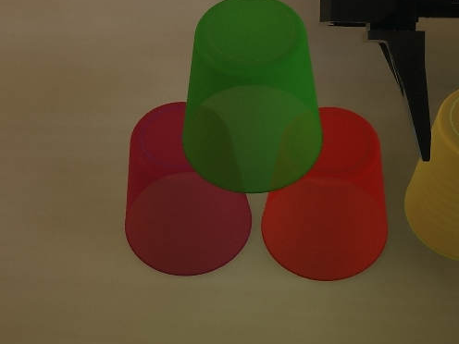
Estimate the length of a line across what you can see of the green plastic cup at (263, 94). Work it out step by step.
Real size ≈ 6.5 cm
Opposite edges: (188, 94), (316, 94)
Size in the image = 316 - 188 = 128 px
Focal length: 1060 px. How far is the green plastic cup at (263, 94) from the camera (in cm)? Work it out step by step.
Depth = focal length · real size / size in the image = 1060 · 6.5 / 128 = 53.8 cm
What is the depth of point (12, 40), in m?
0.73
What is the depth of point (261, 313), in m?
0.60
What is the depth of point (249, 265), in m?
0.62
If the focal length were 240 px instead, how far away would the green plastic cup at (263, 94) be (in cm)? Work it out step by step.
Depth = focal length · real size / size in the image = 240 · 6.5 / 128 = 12.2 cm
